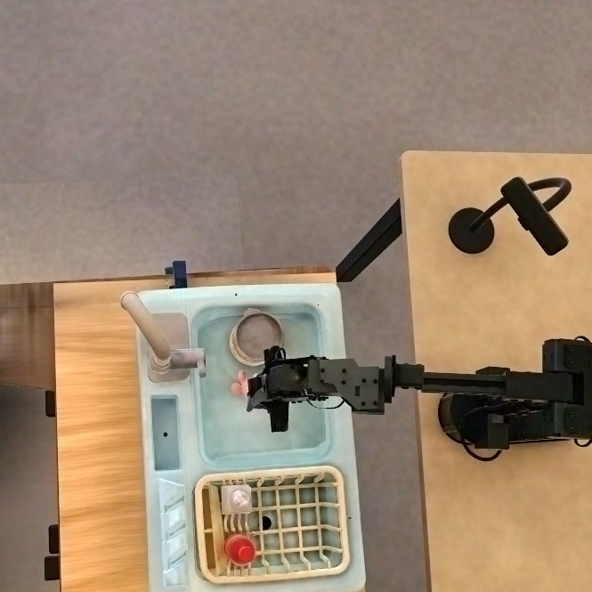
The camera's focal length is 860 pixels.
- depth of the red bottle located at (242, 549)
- The camera is 0.981 m from the red bottle located at (242, 549).
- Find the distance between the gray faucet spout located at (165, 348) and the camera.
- 0.941 m or so.
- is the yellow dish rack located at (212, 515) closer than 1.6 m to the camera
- Yes.
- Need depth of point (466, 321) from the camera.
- Close to 1.287 m.
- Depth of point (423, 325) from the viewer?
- 1.274 m from the camera.
